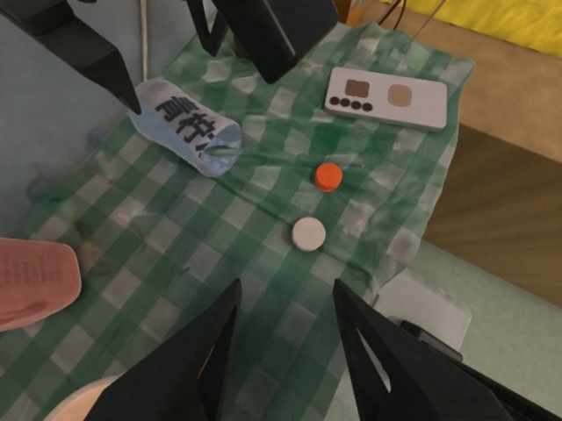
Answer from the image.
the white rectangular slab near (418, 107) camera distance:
26 centimetres.
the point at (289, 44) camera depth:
7 centimetres.
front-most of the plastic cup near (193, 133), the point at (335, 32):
The plastic cup near (193, 133).
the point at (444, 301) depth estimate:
63 centimetres.
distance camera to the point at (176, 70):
30 centimetres.
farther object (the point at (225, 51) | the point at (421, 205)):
The point at (225, 51).
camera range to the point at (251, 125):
27 centimetres.
